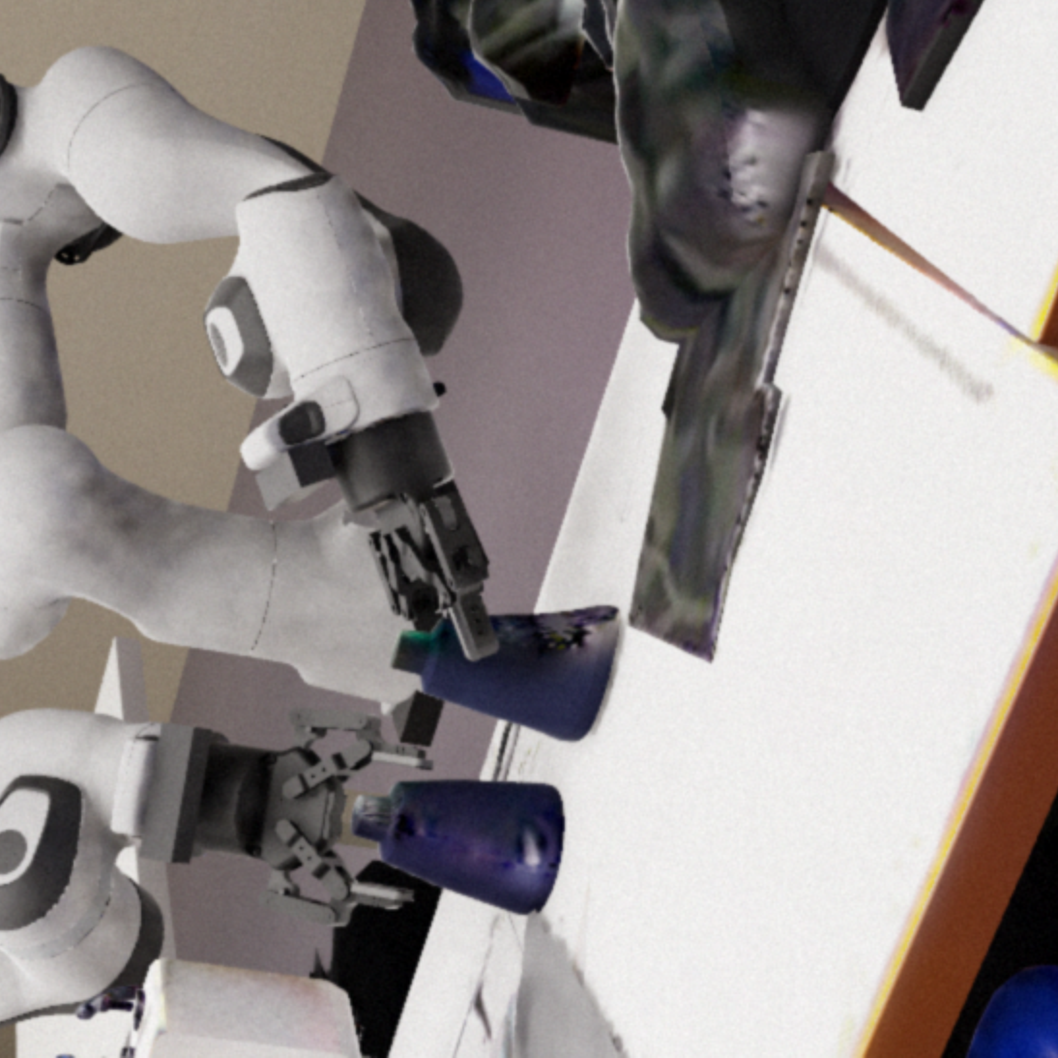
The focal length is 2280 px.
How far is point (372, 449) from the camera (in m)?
1.477
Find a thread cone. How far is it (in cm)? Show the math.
Position in the image: (527, 822)
Endpoints: (377, 842), (562, 849)
Span in the image = √((562 − 377)² + (849 − 842)²) = 185 px
True span ≈ 12.3 cm
Distance from the camera = focal length × true span ÷ span in the image = 2280 × 12.3 ÷ 185 = 151.6 cm
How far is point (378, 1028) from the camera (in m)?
3.009
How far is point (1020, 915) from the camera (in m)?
1.622
